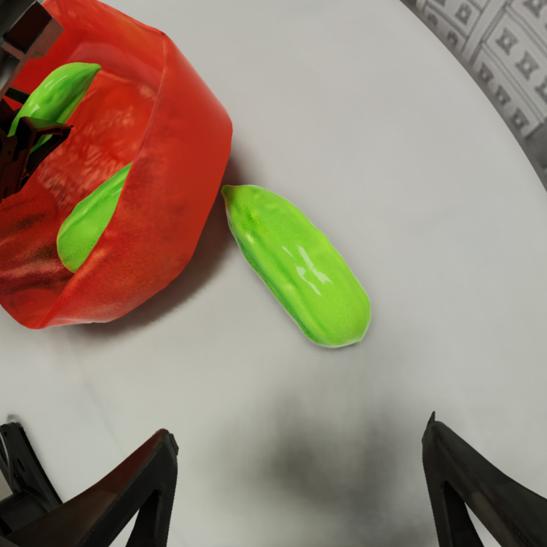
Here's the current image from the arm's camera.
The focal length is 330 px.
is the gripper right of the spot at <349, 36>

No.

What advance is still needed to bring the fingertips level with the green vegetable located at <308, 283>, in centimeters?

9.2 cm.

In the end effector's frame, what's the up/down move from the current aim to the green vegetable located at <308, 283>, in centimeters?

1.2 cm up.

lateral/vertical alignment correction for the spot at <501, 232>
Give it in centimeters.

14.9 cm right, 2.7 cm up.

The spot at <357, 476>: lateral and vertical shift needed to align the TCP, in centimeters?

4.0 cm right, 13.1 cm down.

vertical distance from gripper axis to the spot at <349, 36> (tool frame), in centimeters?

18.0 cm up.

